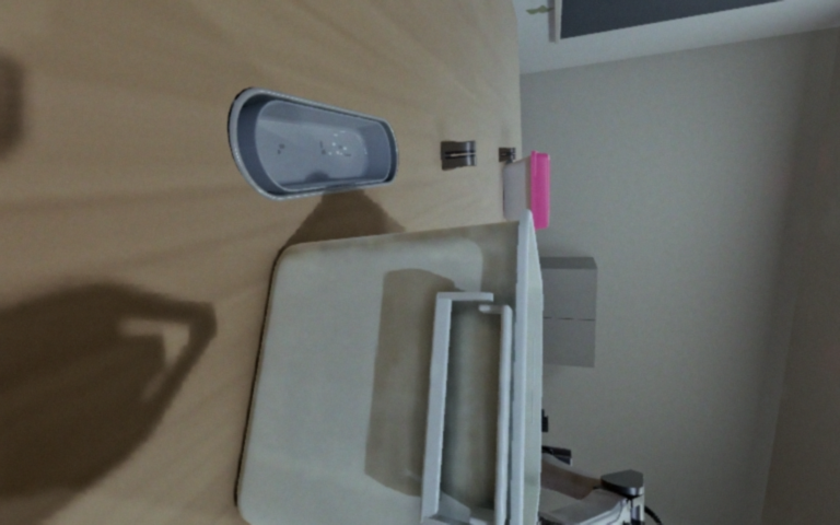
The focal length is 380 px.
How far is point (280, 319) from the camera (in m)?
0.211
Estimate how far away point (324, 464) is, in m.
0.181
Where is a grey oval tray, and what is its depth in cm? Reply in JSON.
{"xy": [331, 161], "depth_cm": 33.5}
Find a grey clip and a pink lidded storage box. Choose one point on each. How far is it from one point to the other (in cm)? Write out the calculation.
Grey clip: at (447, 163), depth ≈ 55.5 cm
Pink lidded storage box: at (529, 188), depth ≈ 117.4 cm
Offset across the image ≈ 30.7 cm
Depth offset = 117.4 - 55.5 = 61.9 cm
Total distance = √(offset across the image² + depth offset²) = √(30.7² + 61.9²) = 69.1 cm
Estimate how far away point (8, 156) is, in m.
0.116
